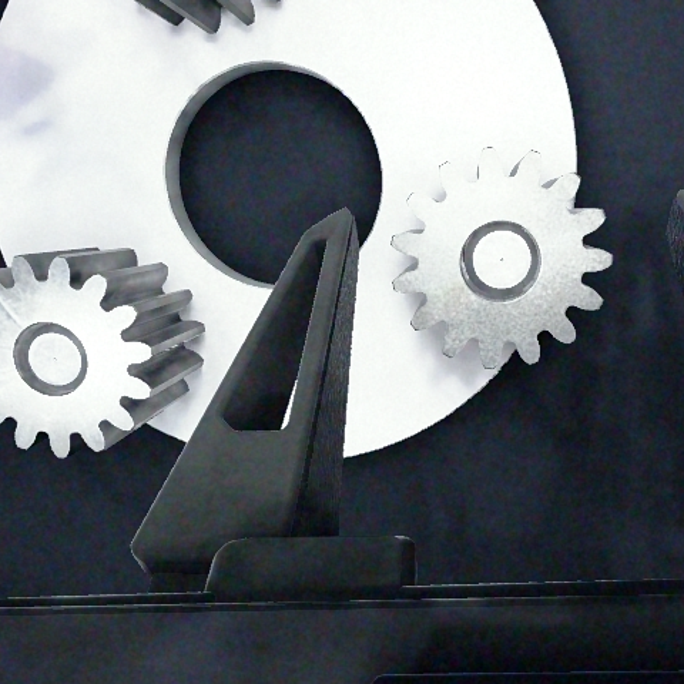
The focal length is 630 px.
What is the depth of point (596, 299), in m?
0.121
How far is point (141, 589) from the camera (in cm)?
17.6
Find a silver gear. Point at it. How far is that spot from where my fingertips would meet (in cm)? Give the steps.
Where the fingertips would meet: at (511, 214), depth ≈ 11.8 cm
Silver gear: at (114, 307), depth ≈ 12.9 cm
Ahead = object depth − fingertip depth = 12.9 − 11.8 = 1.1 cm
Right of the fingertips ≈ -7.9 cm
Down from the fingertips ≈ 1.7 cm
Straight-line distance = √(ahead² + right² + down²) = √(1.1² + (-7.9)² + 1.7²) = 8.2 cm
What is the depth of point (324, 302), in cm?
9.3
